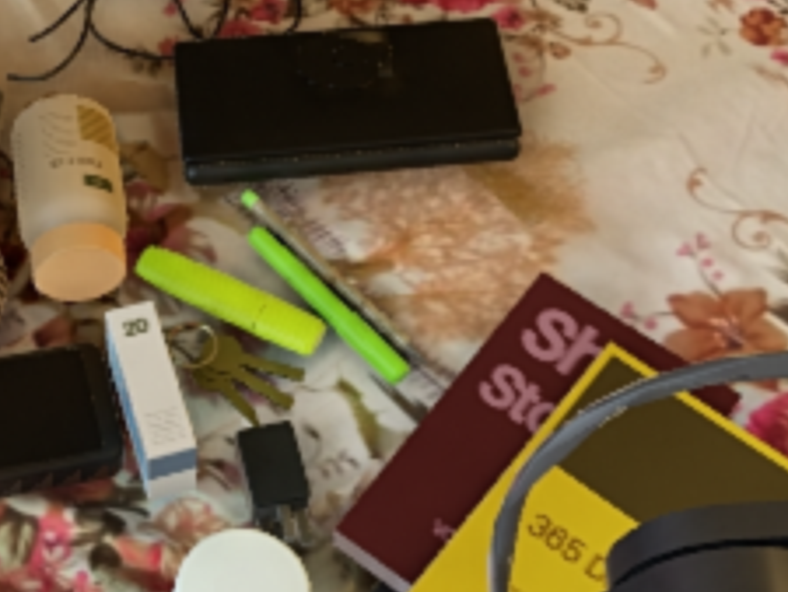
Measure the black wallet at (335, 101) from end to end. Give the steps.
Real span ≈ 19.1 cm
Opposite edges: (179, 114), (514, 88)
Span in the image = √((514 − 179)² + (114 − 88)²) = 336 px
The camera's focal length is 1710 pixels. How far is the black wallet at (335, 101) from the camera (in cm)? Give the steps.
Depth = focal length × real span ÷ span in the image = 1710 × 19.1 ÷ 336 = 97.2 cm
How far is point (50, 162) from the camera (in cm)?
89.5
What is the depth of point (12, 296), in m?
0.907
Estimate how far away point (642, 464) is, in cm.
81.9
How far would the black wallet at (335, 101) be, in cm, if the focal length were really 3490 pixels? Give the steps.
Depth = focal length × real span ÷ span in the image = 3490 × 19.1 ÷ 336 = 198.4 cm
